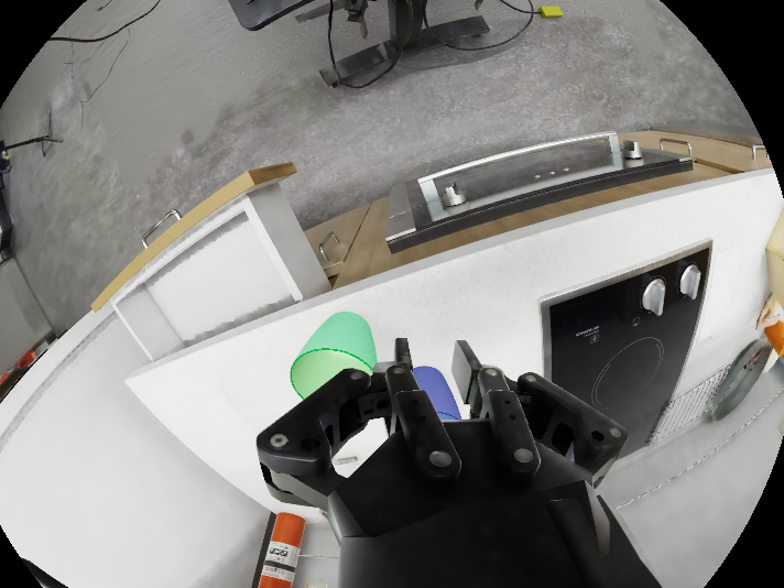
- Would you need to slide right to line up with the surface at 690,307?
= Yes
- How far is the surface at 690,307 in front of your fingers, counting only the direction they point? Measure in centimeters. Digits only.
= 8.9
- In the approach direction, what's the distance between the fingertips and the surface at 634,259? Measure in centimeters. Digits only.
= 9.2
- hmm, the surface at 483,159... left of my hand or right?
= right
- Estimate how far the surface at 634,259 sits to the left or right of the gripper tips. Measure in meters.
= 0.255 right
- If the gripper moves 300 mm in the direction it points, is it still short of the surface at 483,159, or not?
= Yes
